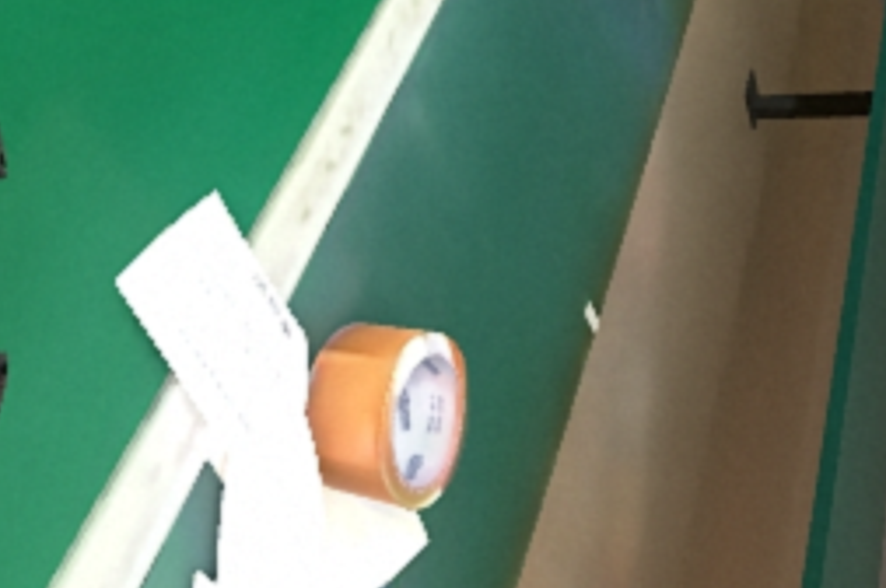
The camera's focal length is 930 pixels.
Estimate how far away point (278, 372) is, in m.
0.506
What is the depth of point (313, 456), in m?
0.524
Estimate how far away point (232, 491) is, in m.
0.480
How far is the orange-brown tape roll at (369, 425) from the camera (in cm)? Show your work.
True size ≈ 9.6 cm
Edge pixels: (376, 500), (397, 329)
Size in the image = sqrt((397 - 376)^2 + (500 - 329)^2) = 172 px
Distance from the camera = focal length * true size / size in the image = 930 * 9.6 / 172 = 51.9 cm
